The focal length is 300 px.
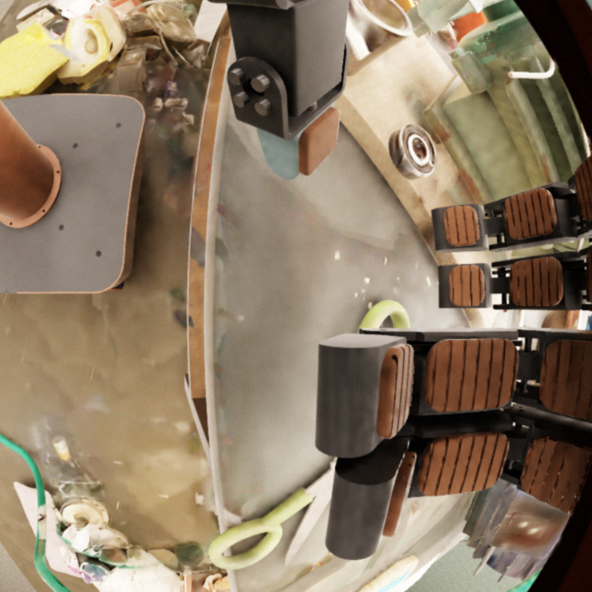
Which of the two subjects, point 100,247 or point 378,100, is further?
point 100,247

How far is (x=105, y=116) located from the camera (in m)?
0.486

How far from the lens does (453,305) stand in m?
0.118

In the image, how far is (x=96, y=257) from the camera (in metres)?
0.522

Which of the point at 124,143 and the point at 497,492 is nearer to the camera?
the point at 497,492

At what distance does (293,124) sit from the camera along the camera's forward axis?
0.070 metres

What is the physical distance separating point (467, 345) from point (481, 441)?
0.026 metres

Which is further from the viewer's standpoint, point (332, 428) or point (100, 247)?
point (100, 247)

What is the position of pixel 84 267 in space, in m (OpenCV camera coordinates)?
(-0.444, -0.061, 0.511)

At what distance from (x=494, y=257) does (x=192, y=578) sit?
151.4cm

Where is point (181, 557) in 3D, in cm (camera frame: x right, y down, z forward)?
(-46.3, 106.2, 80.5)

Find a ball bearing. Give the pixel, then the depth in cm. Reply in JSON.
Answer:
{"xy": [408, 151], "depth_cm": 14.4}

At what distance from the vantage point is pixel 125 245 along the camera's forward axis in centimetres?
55.5

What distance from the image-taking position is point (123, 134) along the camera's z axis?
514 millimetres

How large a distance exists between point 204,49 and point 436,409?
1.167 meters

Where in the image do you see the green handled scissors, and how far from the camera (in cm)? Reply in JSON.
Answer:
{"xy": [322, 491], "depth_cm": 16.4}

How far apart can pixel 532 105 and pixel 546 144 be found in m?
0.025

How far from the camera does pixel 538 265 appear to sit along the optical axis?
83 mm

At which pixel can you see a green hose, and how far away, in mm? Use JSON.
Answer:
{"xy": [39, 486], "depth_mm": 521}

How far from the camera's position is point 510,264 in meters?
0.100
